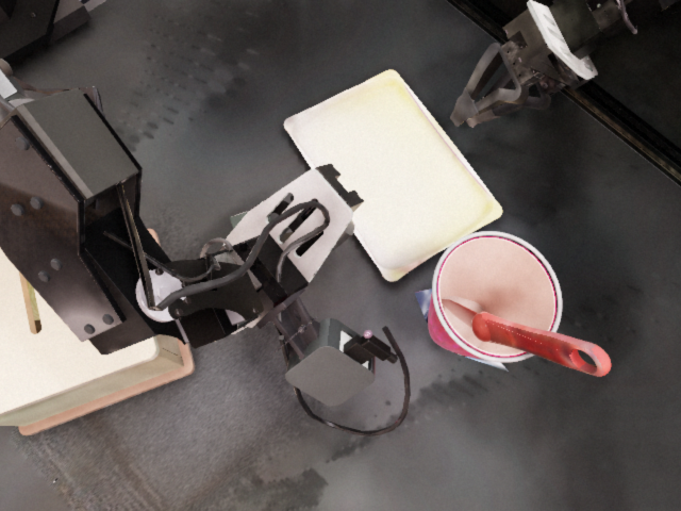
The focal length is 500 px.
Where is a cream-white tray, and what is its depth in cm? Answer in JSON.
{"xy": [414, 179], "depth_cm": 51.6}
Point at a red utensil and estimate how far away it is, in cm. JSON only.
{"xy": [500, 331], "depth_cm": 36.5}
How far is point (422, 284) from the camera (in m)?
0.484
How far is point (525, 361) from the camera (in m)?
0.464
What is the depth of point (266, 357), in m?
0.456
